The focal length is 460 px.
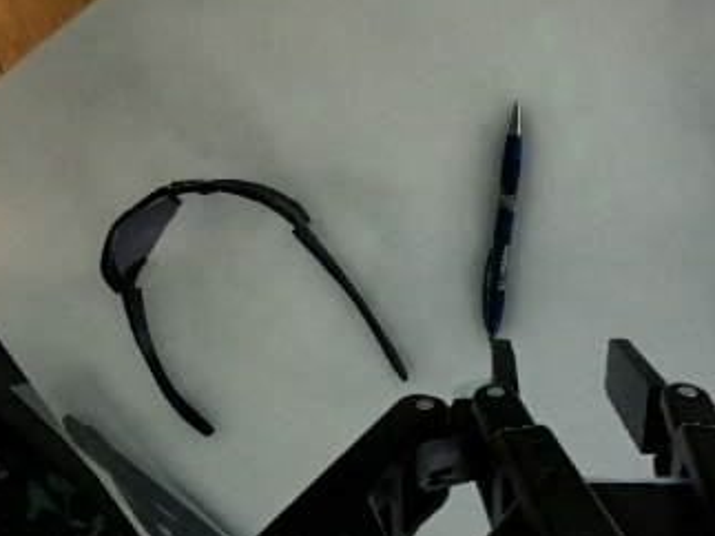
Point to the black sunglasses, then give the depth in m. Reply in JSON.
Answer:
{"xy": [127, 258], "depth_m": 0.340}

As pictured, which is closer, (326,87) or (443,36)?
(443,36)

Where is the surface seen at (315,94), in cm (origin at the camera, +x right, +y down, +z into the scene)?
(-1.9, -10.3, 29.4)

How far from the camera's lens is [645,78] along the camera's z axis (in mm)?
224

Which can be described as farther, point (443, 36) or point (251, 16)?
point (251, 16)

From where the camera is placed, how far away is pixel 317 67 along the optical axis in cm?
29.1

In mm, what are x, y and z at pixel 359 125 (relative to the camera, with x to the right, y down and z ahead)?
(7, -85, 288)

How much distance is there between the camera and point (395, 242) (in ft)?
0.963

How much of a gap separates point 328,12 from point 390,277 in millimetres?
158

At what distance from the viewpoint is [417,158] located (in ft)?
0.915

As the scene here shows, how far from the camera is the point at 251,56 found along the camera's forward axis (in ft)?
1.000

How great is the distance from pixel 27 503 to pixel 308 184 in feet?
2.232

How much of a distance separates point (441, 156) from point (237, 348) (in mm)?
193

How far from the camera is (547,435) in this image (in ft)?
0.287

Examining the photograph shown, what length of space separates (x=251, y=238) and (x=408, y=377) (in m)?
0.138

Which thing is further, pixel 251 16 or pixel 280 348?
pixel 280 348

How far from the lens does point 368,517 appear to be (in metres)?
0.080

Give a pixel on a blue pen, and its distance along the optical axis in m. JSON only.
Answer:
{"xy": [490, 300], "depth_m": 0.268}

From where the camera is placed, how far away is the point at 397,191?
287 mm
